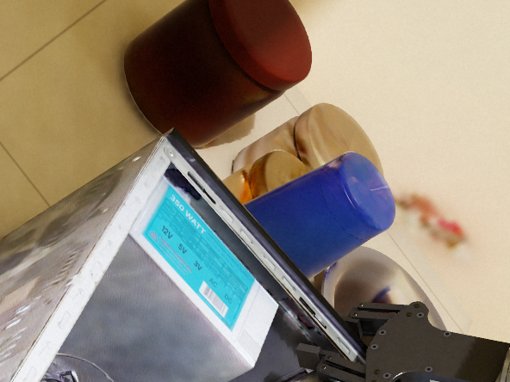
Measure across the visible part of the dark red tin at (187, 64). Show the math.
True size ≈ 11.8 cm
Edges: (157, 20), (231, 128)
Size in the image = √((231 - 157)² + (128 - 20)²) = 131 px
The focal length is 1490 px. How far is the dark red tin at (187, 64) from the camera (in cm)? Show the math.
Depth = focal length × true size / size in the image = 1490 × 11.8 / 131 = 134.2 cm
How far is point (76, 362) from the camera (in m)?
1.046
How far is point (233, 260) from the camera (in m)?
1.043
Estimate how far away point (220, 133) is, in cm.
135.9
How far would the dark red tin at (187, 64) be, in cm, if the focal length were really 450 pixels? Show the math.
Depth = focal length × true size / size in the image = 450 × 11.8 / 131 = 40.5 cm
